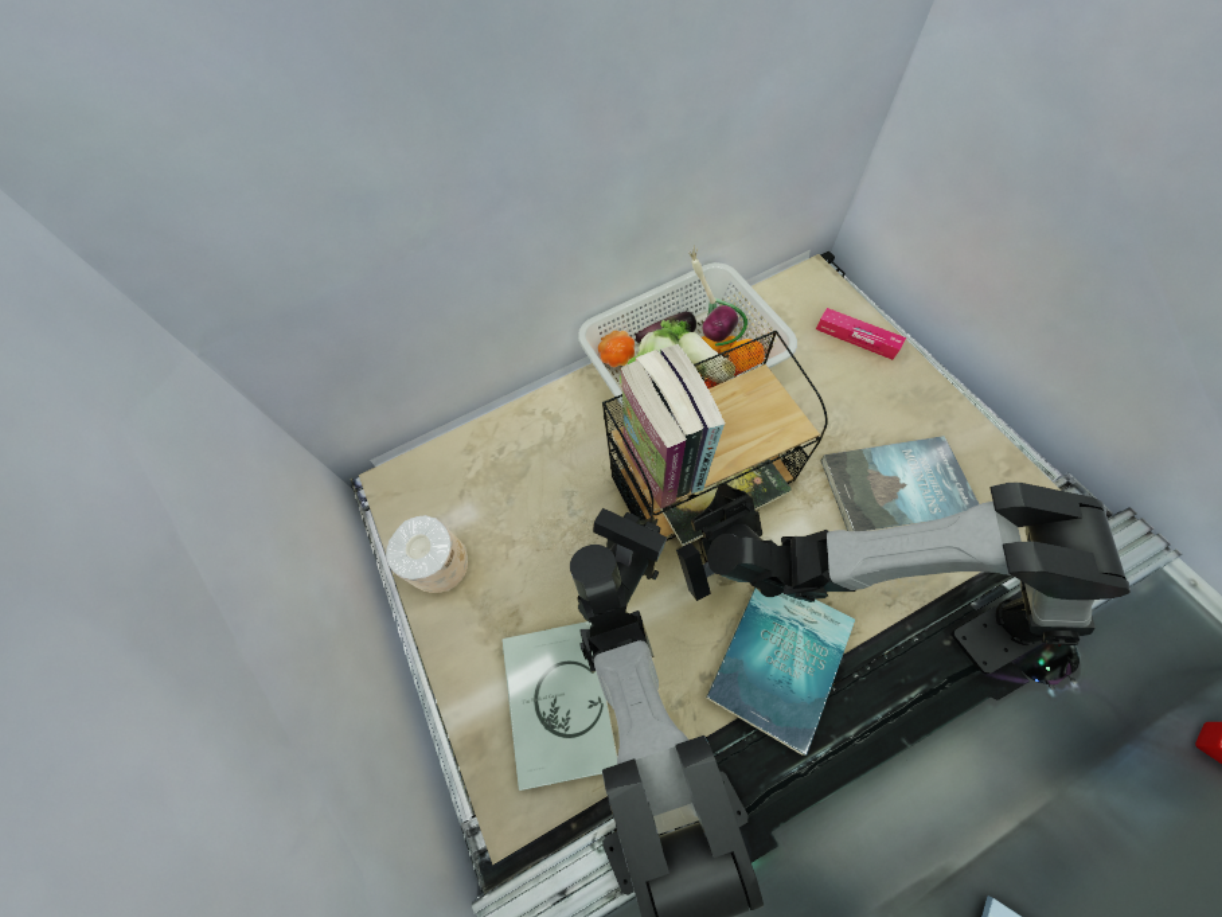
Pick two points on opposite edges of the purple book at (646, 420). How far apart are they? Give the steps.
Real size ≈ 18.1 cm
Endpoints: (621, 367), (678, 485)
Size in the image = √((678 - 621)² + (485 - 367)²) = 131 px
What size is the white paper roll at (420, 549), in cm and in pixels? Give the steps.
Real size ≈ 13.9 cm
Endpoints: (399, 528), (455, 584)
Size in the image = √((455 - 399)² + (584 - 528)²) = 79 px
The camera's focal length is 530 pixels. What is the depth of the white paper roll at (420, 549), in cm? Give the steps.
Depth = focal length × real size / size in the image = 530 × 13.9 / 79 = 93.3 cm
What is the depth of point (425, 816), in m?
0.724
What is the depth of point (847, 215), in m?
1.143
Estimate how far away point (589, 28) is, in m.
0.629
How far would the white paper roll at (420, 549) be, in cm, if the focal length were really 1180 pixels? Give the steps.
Depth = focal length × real size / size in the image = 1180 × 13.9 / 79 = 207.6 cm
